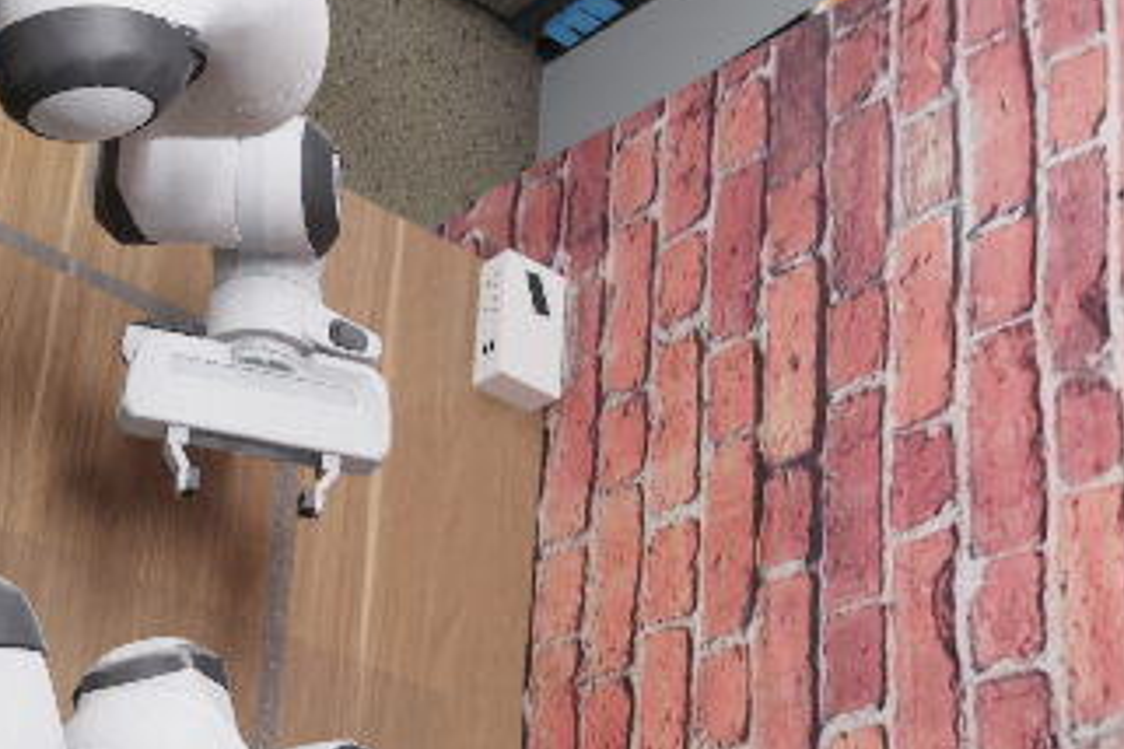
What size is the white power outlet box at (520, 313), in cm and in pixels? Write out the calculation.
Actual size ≈ 14.5 cm
Endpoints: (514, 405), (525, 259)
Size in pixels = √((525 − 514)² + (405 − 259)²) = 146 px
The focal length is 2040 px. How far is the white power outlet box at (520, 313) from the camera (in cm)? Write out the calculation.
Distance = focal length × actual size ÷ size in pixels = 2040 × 14.5 ÷ 146 = 202.6 cm
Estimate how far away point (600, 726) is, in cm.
179.0
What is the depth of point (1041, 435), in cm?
151.7
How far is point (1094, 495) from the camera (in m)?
1.465
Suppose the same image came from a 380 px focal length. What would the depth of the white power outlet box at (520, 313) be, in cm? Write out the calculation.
Distance = focal length × actual size ÷ size in pixels = 380 × 14.5 ÷ 146 = 37.7 cm
